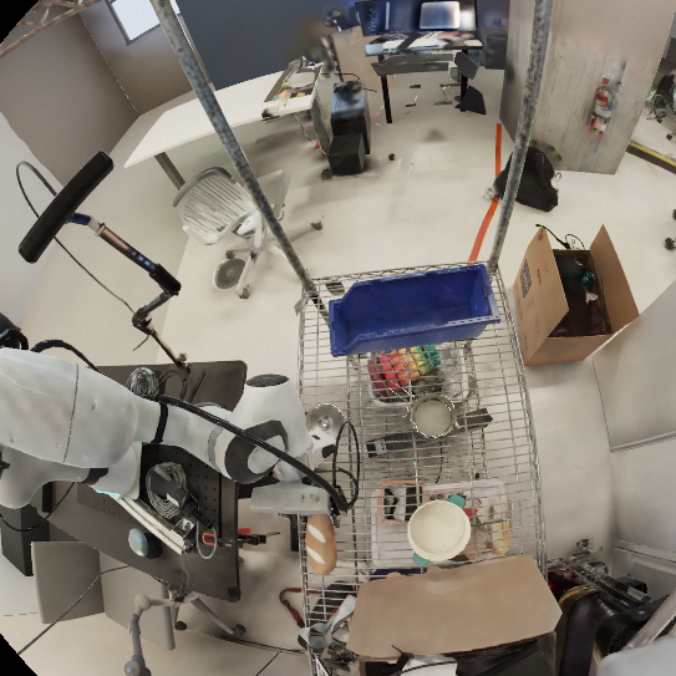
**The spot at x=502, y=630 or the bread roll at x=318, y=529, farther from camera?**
bread roll at x=318, y=529

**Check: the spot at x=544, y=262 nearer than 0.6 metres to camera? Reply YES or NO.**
NO

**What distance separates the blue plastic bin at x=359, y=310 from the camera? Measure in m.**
0.786

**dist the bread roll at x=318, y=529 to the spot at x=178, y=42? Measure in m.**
0.869

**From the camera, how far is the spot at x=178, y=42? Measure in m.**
0.296

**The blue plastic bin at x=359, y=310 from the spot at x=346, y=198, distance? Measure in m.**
1.481

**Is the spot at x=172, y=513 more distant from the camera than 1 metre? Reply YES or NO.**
NO

